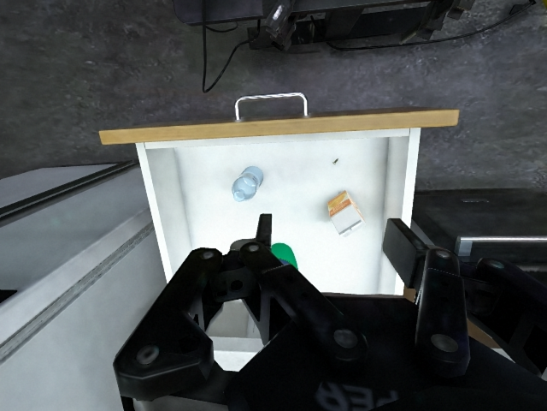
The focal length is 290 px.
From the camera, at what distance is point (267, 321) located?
103mm

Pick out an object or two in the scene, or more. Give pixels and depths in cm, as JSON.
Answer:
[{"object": "small clear bottle", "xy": [248, 176], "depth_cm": 43.6}]

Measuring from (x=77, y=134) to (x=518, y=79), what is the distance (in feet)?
5.84

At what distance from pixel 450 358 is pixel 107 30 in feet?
4.75

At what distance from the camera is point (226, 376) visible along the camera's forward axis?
76mm

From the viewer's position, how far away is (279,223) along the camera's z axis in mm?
535

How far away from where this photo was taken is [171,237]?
48.8 centimetres

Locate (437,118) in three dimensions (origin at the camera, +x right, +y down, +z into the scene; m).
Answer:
(0.191, -0.101, 0.332)

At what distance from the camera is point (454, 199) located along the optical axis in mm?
989

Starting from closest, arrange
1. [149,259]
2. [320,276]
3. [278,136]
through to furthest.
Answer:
[278,136] → [320,276] → [149,259]

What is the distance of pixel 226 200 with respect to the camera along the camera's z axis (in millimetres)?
531

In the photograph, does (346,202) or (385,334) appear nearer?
(385,334)

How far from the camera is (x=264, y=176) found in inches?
19.98

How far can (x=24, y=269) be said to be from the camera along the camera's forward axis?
1.358ft

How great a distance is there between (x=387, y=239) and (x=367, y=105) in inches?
42.12

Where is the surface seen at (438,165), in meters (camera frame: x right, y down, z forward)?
(0.665, -0.161, 1.153)

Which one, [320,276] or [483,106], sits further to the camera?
[483,106]

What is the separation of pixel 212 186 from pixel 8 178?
1005 mm
